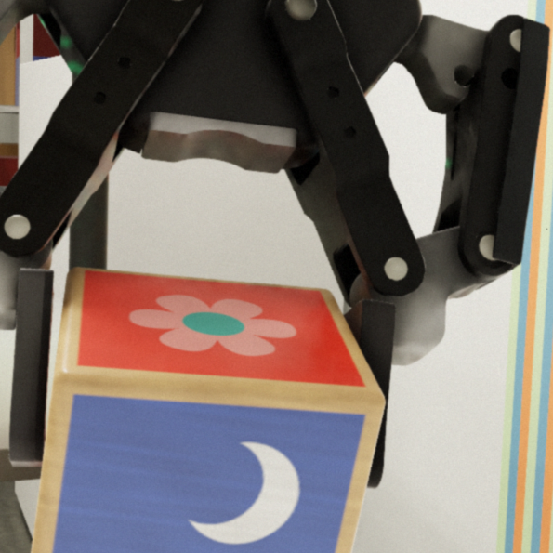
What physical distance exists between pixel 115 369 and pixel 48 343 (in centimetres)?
2.9

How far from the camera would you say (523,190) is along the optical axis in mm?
247

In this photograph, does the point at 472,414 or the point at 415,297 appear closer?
the point at 415,297

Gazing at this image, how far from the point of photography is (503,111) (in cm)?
25.2

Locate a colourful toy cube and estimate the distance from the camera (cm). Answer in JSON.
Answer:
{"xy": [169, 446], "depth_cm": 20.2}

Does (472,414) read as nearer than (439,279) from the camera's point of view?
No

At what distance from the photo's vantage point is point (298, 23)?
0.787ft

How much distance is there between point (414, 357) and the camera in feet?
0.810

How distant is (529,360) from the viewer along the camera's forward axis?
4.428 feet

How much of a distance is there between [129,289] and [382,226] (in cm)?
5.3

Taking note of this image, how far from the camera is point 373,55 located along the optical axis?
250 millimetres

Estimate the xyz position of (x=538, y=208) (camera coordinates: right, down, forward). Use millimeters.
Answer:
(294, -76, 1326)

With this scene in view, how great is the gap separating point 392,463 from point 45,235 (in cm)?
173.4

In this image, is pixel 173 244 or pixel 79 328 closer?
pixel 79 328

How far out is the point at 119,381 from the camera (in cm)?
19.7

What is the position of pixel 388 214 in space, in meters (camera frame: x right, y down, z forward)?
(0.023, -0.013, 0.243)

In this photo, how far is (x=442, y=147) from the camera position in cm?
173.6

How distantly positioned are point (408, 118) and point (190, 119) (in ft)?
5.370
